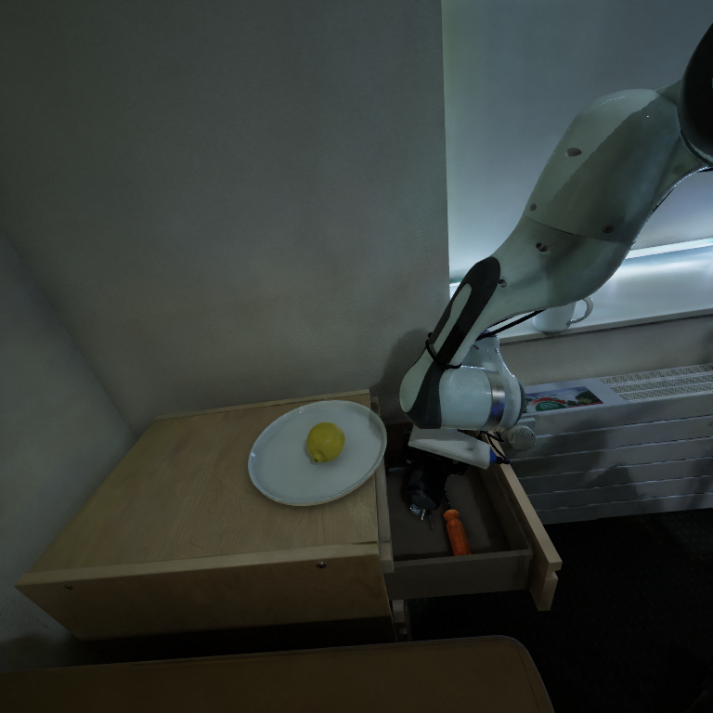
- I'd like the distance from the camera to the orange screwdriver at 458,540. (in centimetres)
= 58.0
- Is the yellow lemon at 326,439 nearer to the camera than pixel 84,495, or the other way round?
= yellow lemon at 326,439
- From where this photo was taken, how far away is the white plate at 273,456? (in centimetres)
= 62.3
